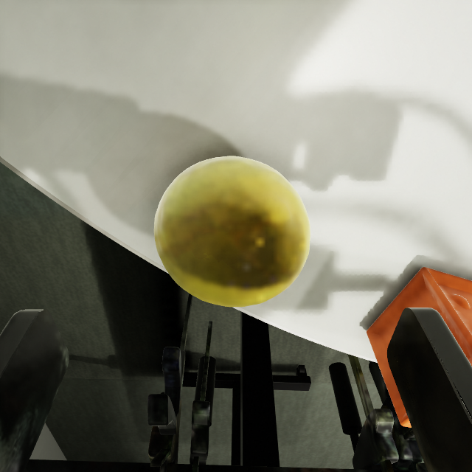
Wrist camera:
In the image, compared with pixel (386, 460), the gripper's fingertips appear higher.
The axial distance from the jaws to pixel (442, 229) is 5.9 cm.
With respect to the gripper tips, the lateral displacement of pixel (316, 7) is 2.7 cm right.
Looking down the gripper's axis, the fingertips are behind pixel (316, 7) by 6.0 cm.
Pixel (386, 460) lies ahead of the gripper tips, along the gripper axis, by 6.6 cm.
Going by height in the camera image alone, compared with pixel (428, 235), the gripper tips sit lower.
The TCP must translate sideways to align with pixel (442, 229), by 9.7 cm right.
